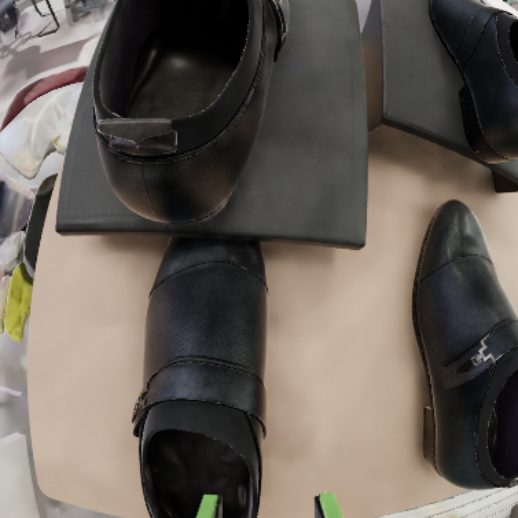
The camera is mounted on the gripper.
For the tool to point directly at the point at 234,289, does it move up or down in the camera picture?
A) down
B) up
B) up
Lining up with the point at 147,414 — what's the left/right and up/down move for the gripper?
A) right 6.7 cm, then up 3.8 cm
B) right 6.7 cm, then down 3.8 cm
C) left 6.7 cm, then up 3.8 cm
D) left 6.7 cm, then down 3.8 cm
C) left 6.7 cm, then up 3.8 cm
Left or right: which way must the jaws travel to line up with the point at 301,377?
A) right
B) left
A) right
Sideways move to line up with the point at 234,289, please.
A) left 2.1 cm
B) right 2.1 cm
A) left 2.1 cm
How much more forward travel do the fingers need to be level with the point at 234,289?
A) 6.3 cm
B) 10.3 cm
A) 6.3 cm
